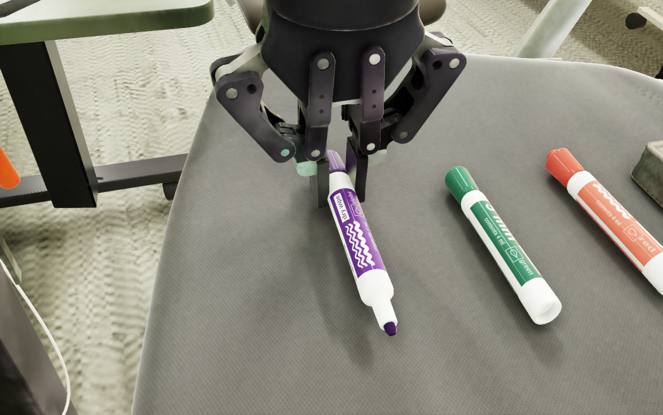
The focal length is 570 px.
> For my lab report, what is the width of the pen at (375, 296), in centimetres? Just the number.
1.7
> I want the one farther from the camera, the pen at (375, 296) or the red marker at (625, 223).
red marker
